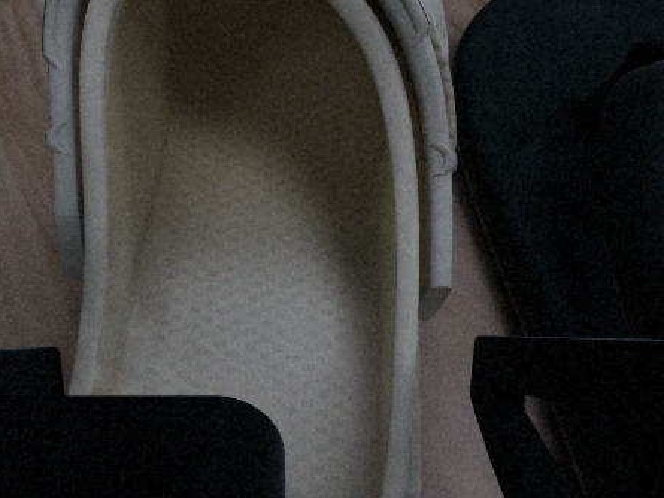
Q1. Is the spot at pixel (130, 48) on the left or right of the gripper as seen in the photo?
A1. Left.

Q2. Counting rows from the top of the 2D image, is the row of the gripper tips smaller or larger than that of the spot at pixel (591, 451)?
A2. The row number is smaller for the gripper tips.

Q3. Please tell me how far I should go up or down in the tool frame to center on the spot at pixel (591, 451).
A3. The up/down move of the end effector in its own frame that lines it up with the spot at pixel (591, 451) is 32 mm down.

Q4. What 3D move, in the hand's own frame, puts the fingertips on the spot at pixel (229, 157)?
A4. It's 13 mm left, 40 mm up and 67 mm forward.

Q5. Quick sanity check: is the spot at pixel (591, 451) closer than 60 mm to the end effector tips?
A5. nope

